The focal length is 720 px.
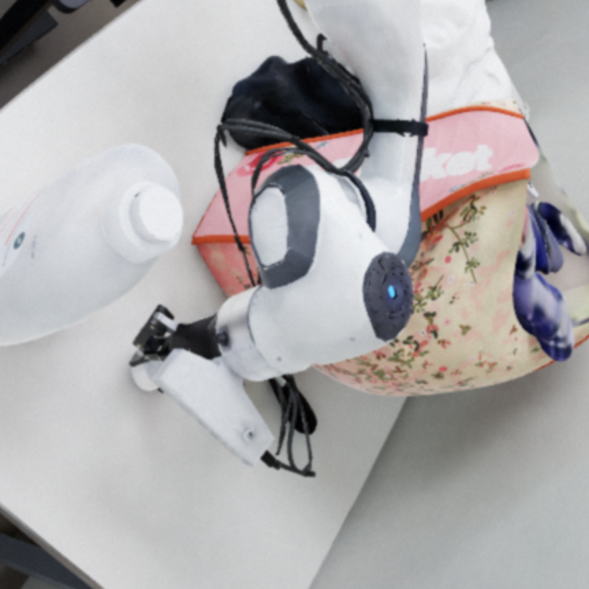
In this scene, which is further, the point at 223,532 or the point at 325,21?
the point at 223,532

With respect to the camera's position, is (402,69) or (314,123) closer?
(402,69)

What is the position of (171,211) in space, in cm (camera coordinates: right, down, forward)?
(-9.0, -6.3, 52.5)

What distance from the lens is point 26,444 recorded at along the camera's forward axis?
0.702m

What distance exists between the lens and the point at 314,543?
995 mm

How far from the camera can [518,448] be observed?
3.214 ft

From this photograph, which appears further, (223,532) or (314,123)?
(314,123)

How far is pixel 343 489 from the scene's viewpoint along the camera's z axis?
105.3 centimetres

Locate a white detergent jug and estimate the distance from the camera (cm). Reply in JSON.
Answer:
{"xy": [36, 284], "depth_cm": 54.0}

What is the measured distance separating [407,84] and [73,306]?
37.0 centimetres

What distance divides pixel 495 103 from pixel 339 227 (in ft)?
1.300

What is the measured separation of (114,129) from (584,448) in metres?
0.739

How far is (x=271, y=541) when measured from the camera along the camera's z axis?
0.934m

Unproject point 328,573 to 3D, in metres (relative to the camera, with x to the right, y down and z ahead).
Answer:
(0.057, 0.405, 0.992)

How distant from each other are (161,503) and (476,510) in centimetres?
43.2

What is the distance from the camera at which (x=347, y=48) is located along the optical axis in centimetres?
64.7

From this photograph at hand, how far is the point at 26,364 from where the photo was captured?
716 millimetres

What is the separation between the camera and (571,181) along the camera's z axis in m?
1.438
